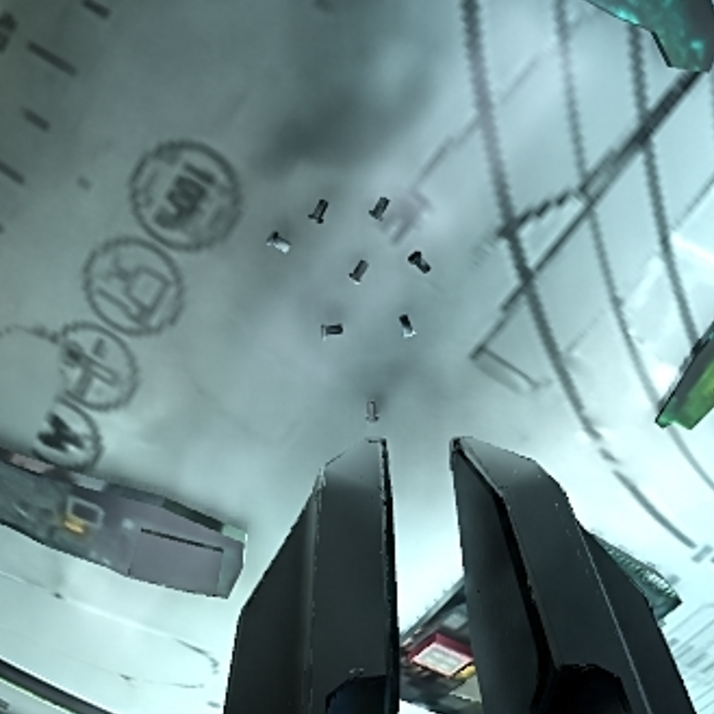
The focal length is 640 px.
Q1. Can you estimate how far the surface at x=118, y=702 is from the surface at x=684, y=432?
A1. 16.4 centimetres

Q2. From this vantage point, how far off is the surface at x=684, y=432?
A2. 11.5 centimetres

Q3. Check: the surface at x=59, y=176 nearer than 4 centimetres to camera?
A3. nope

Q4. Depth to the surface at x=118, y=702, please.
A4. 15.8 centimetres

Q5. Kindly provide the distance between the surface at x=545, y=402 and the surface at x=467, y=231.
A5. 3.5 centimetres

